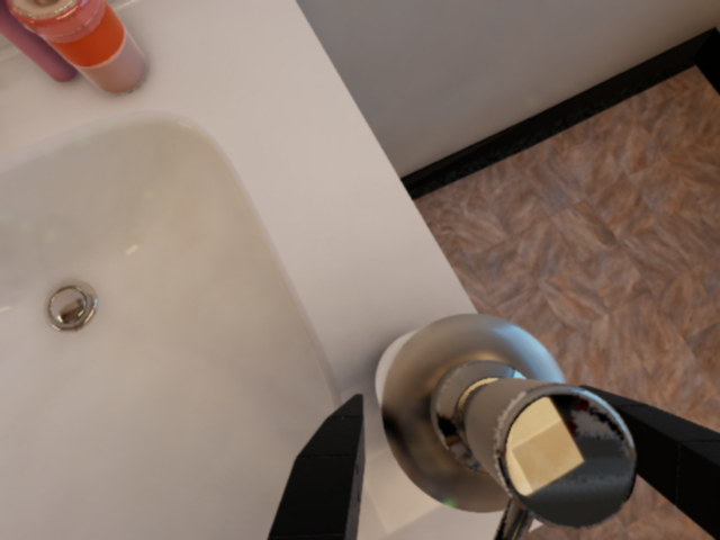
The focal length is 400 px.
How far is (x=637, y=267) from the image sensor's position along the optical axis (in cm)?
111.3

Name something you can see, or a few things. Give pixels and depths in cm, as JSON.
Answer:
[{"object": "orange pink container", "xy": [110, 51], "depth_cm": 26.0}, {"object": "sink drain stopper", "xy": [73, 309], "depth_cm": 40.1}]

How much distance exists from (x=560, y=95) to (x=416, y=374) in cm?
115.3

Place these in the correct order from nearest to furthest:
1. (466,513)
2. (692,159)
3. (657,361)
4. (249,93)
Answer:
(466,513) → (249,93) → (657,361) → (692,159)

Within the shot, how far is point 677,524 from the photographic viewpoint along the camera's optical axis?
0.985m

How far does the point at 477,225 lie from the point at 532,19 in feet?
1.841

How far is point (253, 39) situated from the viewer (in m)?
0.303

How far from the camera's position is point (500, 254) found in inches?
44.33

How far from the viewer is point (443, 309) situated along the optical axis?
26.0 cm

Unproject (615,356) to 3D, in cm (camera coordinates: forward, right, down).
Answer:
(106.6, 67.8, 22.8)

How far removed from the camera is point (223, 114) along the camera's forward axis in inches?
11.46

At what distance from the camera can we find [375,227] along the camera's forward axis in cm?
27.2

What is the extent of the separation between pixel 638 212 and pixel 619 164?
14.9 cm

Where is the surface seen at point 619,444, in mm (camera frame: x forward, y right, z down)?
(75, 48, 32)

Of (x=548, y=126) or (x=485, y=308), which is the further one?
(x=548, y=126)

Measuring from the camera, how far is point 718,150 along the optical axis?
3.863 feet

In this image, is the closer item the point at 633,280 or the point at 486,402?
the point at 486,402

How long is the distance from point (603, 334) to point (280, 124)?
1097 millimetres
